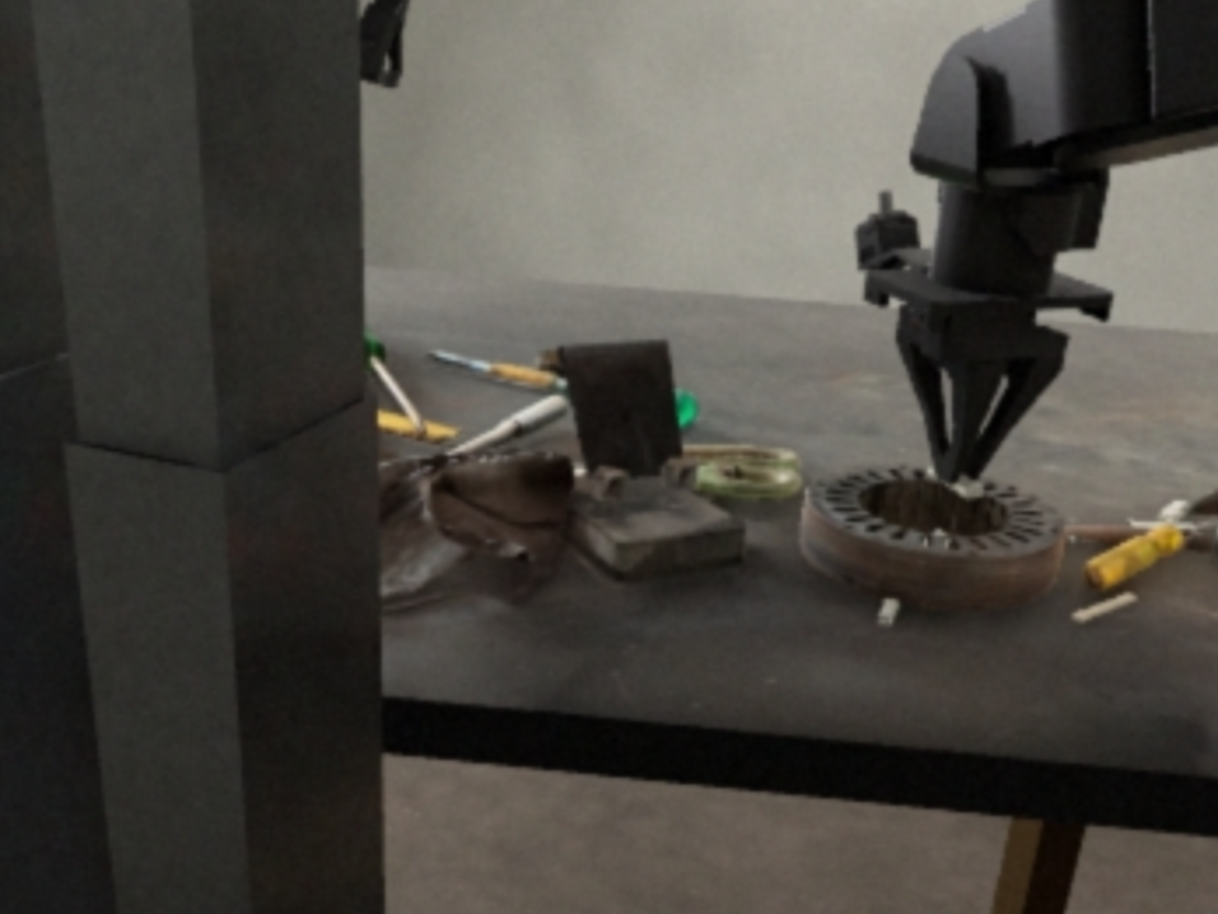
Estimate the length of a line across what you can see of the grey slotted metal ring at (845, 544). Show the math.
Real size ≈ 12.6 cm
Opposite edges: (802, 516), (1060, 559)
Apparent size = √((1060 - 802)² + (559 - 516)²) = 262 px
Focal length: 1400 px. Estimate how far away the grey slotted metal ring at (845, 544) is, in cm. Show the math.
Depth = focal length · real size / apparent size = 1400 · 12.6 / 262 = 67.3 cm
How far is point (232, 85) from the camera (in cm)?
30.7
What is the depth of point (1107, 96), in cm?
55.4
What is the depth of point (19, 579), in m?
0.407
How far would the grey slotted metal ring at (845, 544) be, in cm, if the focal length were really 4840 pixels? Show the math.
Depth = focal length · real size / apparent size = 4840 · 12.6 / 262 = 232.8 cm
